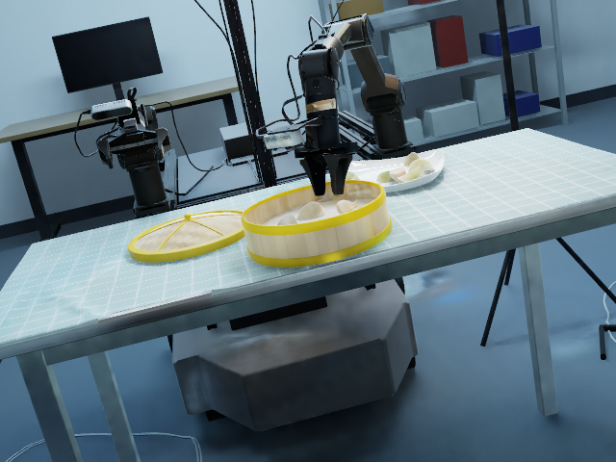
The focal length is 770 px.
Input: What distance is the bamboo steamer basket seen at [343, 235] from the camera at in feet? Return JSON.
Output: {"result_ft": 4.1}
Input: Seen from the camera, which is farther off, the point at [563, 425] or the point at [175, 281]? Return JSON.
Output: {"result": "point at [563, 425]"}
Input: How far into the scene is the point at [99, 310], counting from the camera in feet? Return JSON.
Output: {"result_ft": 4.1}
Input: Pick the farther one: the bamboo steamer lid seen at [157, 239] or the point at [47, 455]. Return JSON.
Output: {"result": "point at [47, 455]"}
Input: How far is the point at [512, 198] from where the picture was taken in feet? Return JSON.
Output: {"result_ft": 4.5}
